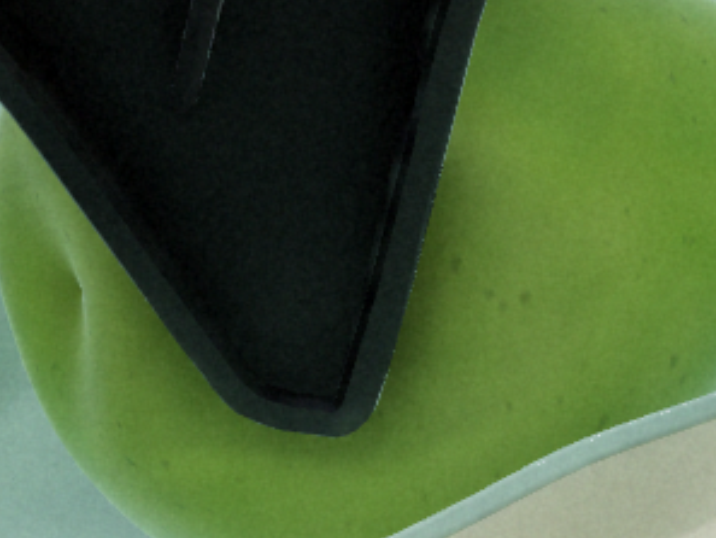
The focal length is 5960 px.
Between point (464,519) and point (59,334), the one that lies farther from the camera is point (59,334).
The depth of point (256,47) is 521 mm.
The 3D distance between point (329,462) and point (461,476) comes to 12 mm.
